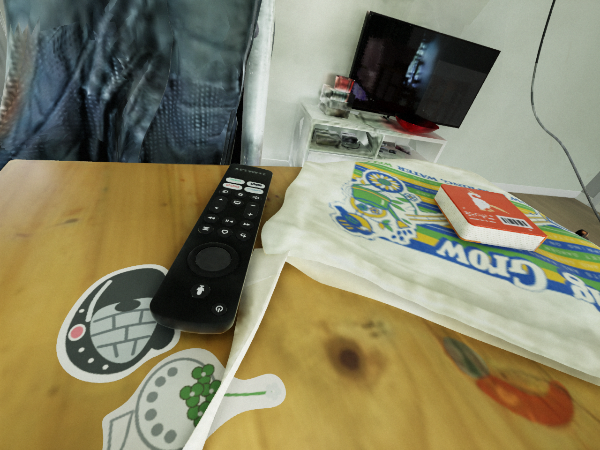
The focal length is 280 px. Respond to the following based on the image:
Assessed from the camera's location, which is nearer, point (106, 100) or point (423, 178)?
point (423, 178)

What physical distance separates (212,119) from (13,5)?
191 mm

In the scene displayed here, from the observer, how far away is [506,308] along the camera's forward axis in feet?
0.589

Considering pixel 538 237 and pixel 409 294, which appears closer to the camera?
pixel 409 294

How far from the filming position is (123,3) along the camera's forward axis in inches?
11.64

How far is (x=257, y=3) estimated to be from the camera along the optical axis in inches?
11.98

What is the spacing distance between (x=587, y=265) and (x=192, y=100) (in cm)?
43.9

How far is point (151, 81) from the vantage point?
0.346 metres

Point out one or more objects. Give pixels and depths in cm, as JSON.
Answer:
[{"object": "black remote", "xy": [220, 233], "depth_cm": 16.3}]

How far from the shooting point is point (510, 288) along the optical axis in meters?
0.200

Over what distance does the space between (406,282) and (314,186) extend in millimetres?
116

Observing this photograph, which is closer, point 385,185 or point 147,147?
point 385,185

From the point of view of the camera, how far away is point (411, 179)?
0.328 m

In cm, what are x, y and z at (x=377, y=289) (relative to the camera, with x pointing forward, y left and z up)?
(17.4, -4.8, -4.1)

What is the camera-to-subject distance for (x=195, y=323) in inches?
4.60

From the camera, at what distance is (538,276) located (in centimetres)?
21.3

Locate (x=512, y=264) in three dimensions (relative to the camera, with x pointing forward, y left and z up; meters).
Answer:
(0.223, -0.172, -0.032)

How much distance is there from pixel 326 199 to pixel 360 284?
0.298 ft
